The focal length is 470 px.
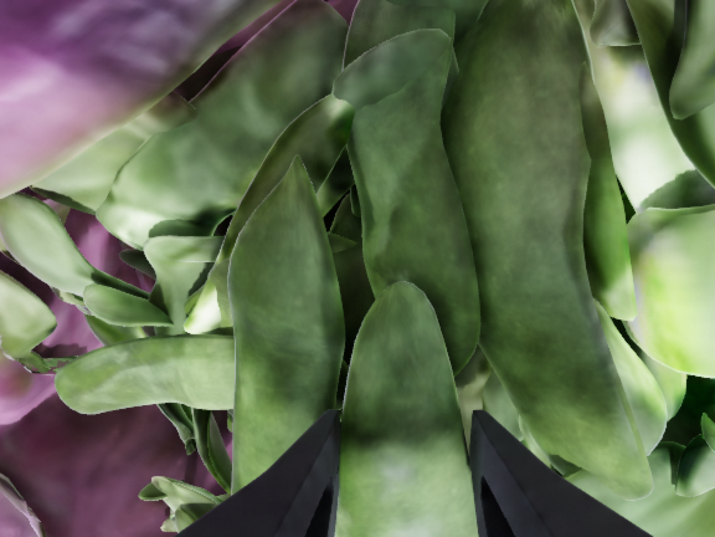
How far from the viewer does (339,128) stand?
0.108 meters

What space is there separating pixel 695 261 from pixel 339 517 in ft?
0.319

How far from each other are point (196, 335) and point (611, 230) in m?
0.112

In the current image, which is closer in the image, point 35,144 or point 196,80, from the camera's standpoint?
point 35,144

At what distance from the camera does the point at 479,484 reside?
0.322 ft

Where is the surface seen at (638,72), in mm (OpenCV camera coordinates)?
(57, -40, 90)

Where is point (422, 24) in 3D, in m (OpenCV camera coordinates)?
(0.014, -0.051, 0.098)

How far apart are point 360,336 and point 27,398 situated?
146 millimetres

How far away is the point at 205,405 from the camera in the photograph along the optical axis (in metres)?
0.149

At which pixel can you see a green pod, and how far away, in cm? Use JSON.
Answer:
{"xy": [529, 106], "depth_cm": 9.1}

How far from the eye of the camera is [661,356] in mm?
97

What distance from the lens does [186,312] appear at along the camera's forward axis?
0.464ft

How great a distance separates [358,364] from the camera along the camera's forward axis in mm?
99

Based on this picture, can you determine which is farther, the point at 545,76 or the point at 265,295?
the point at 265,295

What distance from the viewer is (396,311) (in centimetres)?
9.7

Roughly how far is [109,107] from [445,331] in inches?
3.44

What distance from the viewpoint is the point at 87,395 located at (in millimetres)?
158
